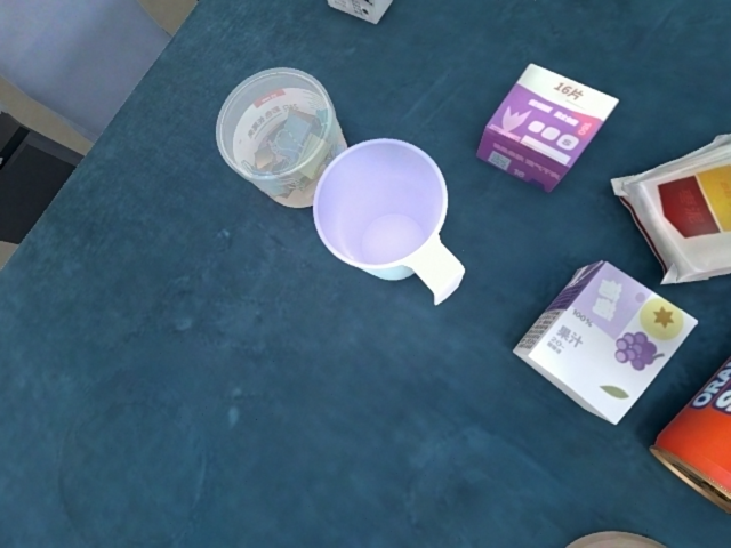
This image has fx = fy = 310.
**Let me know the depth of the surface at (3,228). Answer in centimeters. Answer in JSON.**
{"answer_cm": 42.7}

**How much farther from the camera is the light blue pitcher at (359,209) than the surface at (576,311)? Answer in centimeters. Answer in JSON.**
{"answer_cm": 4.2}

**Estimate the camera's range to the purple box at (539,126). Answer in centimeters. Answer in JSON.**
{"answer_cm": 23.4}

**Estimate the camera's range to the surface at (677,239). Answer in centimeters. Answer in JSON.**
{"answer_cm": 21.7}

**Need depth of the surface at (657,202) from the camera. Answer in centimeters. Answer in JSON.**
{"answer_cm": 22.4}

